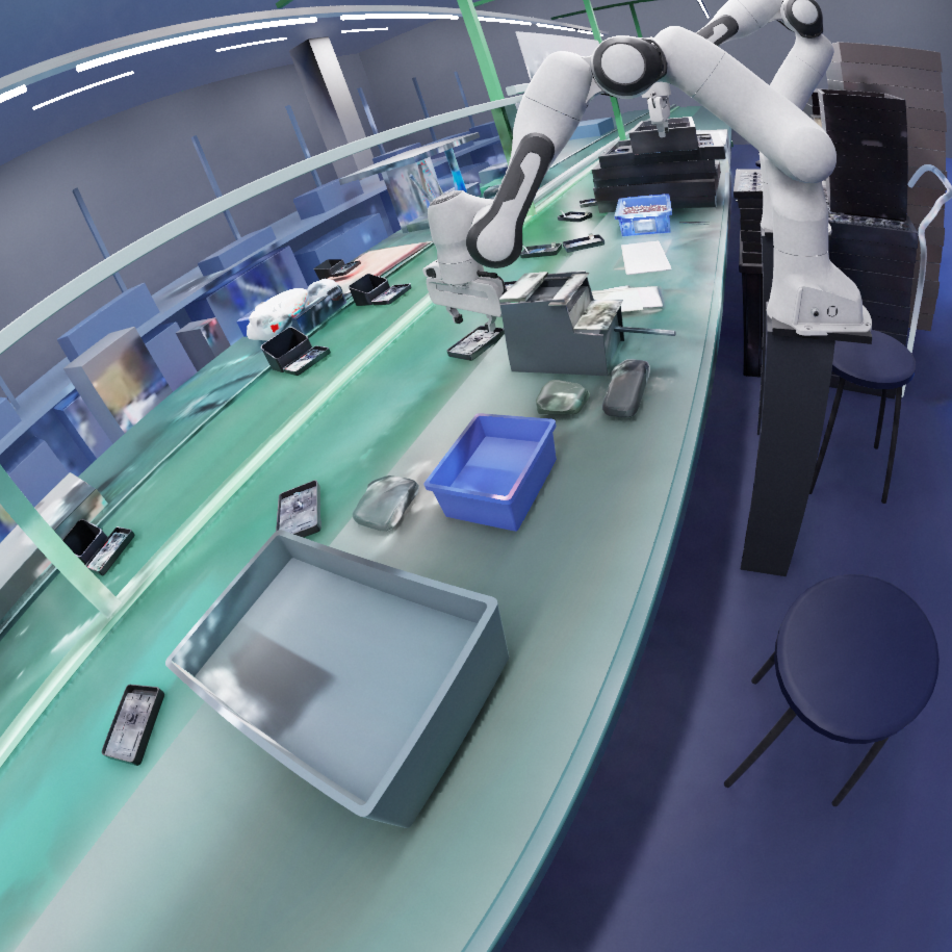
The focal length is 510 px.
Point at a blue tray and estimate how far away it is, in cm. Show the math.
Position in the image: (500, 463)
Endpoints: (463, 520), (520, 416)
Span in the image = √((520 − 463)² + (520 − 416)²) = 119 px
Physical span ≈ 16.9 cm
Depth = focal length × physical span ÷ span in the image = 510 × 16.9 ÷ 119 = 72.4 cm
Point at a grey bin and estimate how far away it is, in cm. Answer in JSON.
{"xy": [305, 634], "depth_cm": 53.5}
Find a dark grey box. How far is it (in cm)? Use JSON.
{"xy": [558, 323], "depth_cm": 83.7}
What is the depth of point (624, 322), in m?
0.99
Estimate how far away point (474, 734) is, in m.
0.45
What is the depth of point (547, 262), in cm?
143.1
